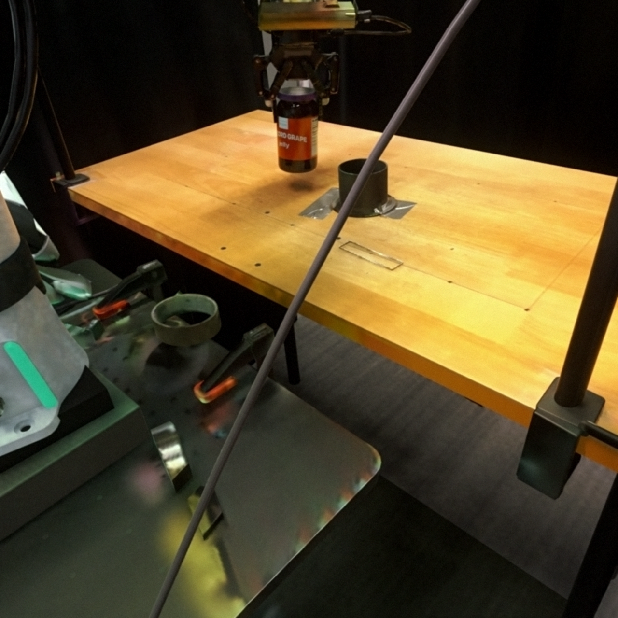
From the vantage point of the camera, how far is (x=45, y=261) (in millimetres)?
691

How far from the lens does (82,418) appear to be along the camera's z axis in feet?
1.588

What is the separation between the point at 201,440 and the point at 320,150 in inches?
31.06

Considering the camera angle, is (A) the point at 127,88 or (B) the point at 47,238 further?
(A) the point at 127,88

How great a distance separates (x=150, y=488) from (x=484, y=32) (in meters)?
1.129

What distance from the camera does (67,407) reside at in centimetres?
47.3

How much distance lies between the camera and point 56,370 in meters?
0.475

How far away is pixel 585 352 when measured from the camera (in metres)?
0.445

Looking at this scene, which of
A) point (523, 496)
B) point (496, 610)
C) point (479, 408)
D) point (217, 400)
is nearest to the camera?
point (217, 400)

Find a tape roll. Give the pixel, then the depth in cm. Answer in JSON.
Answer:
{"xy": [187, 336], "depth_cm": 63.6}

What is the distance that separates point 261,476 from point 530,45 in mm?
1034

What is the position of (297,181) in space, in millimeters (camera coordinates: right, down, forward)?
(-22, -240, 1005)

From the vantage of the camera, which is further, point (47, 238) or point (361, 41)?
point (361, 41)

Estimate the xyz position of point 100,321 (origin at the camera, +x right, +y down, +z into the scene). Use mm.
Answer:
(-264, 16, 674)

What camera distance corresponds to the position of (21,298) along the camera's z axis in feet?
1.443

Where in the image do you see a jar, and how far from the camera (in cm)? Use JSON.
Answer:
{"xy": [304, 114], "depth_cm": 87.5}

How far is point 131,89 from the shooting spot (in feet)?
4.006

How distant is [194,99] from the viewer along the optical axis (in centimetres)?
136.3

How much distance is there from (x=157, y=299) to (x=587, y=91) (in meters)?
0.992
